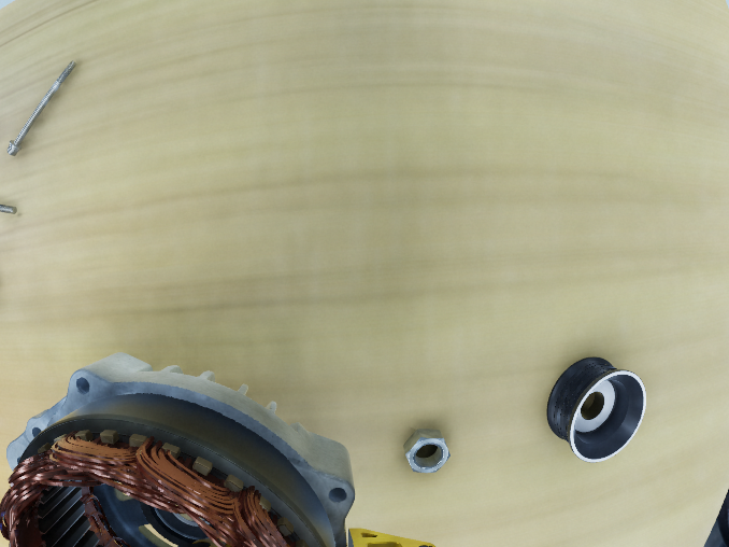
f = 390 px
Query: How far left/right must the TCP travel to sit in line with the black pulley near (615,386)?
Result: right by 17.0 centimetres
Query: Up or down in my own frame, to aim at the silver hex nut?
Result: up
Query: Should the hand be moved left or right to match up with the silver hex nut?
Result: right
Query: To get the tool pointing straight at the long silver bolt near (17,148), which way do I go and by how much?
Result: left by 19.3 centimetres, up by 18.3 centimetres
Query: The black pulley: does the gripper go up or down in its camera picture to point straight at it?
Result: up
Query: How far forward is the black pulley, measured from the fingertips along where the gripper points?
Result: about 5.8 centimetres
